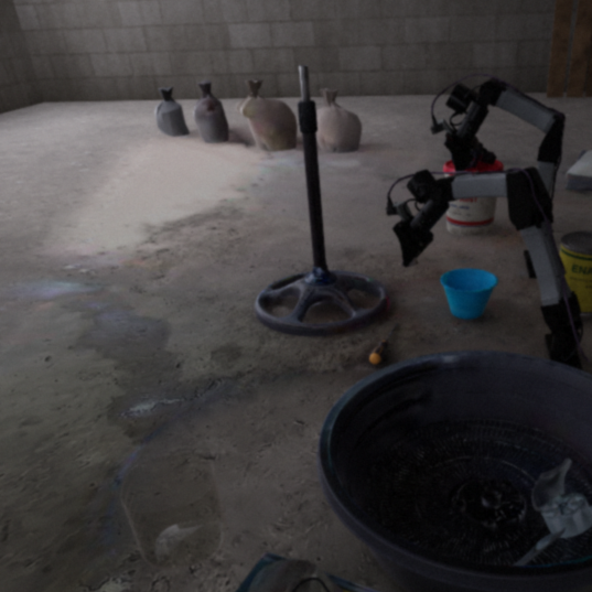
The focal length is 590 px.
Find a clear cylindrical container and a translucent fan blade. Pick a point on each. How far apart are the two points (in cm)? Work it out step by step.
Clear cylindrical container: at (178, 538), depth ≈ 94.7 cm
Translucent fan blade: at (563, 515), depth ≈ 89.8 cm
Gap in the image plane ≈ 60.7 cm
Depth gap = 94.7 - 89.8 = 4.9 cm
Distance = sqrt(gap in the image plane^2 + depth gap^2) = sqrt(60.7^2 + 4.9^2) = 60.9 cm
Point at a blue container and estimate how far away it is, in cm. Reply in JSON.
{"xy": [466, 287], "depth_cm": 177.5}
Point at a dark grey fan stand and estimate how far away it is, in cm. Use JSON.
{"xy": [321, 279], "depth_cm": 176.3}
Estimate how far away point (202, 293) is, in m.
1.939
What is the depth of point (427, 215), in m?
1.603
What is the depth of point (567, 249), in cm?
161.0
